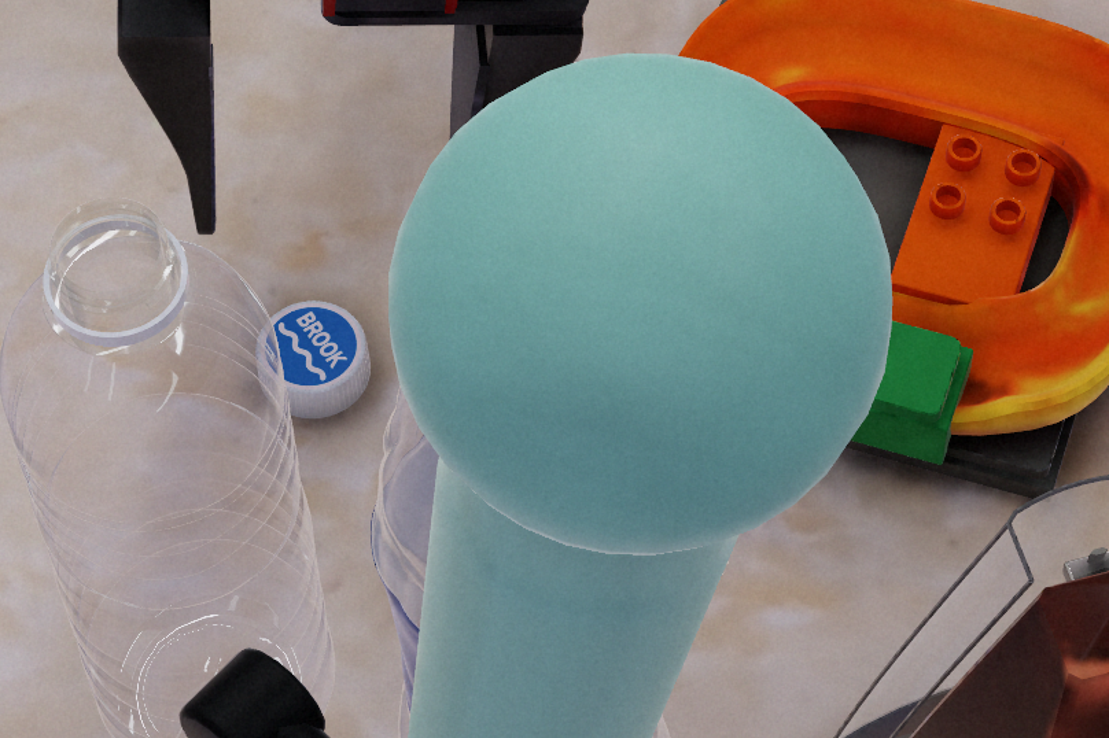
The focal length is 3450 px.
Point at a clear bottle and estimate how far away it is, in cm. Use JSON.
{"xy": [153, 560], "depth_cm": 76.4}
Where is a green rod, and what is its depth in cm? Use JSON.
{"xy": [578, 350], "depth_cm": 30.7}
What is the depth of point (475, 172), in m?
0.317
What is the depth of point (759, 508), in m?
0.319
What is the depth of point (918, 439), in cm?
88.5
